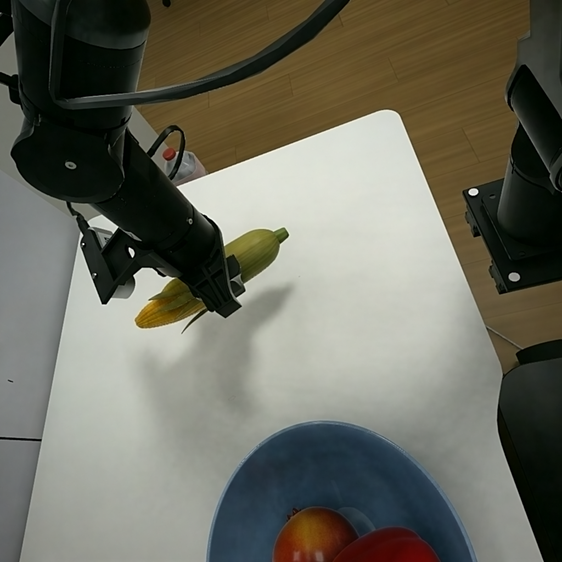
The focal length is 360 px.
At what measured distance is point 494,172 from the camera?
4.141 ft

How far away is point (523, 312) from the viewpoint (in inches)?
41.27

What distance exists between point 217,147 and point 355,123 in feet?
4.668

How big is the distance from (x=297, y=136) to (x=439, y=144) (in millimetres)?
619

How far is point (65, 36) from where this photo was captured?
15.6 cm

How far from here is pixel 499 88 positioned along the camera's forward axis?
4.595 ft

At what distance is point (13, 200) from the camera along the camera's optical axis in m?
0.583

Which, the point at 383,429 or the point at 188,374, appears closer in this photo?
the point at 383,429

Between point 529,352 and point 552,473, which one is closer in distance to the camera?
point 552,473

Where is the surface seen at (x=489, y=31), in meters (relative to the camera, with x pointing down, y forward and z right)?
(-1.064, 1.539, 0.889)

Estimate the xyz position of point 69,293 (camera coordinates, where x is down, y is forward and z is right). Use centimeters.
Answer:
(2.2, 62.7, -36.7)

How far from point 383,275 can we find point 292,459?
0.232 metres

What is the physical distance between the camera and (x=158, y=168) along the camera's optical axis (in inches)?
10.90

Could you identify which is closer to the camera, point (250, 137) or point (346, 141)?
point (346, 141)

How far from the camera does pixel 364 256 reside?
18.18 inches

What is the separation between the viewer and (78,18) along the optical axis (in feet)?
0.496

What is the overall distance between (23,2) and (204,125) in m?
1.968
